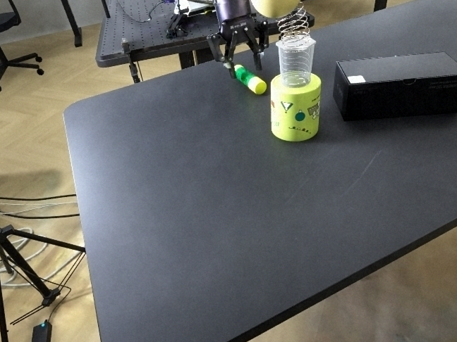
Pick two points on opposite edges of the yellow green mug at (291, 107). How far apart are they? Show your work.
Physical size ≈ 8.1 cm
Edges: (271, 107), (319, 107)
Apparent size = 319 - 271 = 48 px
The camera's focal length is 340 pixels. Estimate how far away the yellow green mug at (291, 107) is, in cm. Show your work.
Distance from the camera = focal length × physical size / apparent size = 340 × 8.1 / 48 = 57.4 cm
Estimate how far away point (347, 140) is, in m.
0.585
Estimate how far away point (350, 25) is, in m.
1.005
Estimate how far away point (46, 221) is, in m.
1.565
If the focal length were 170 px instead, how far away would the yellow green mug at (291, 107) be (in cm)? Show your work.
Distance from the camera = focal length × physical size / apparent size = 170 × 8.1 / 48 = 28.7 cm
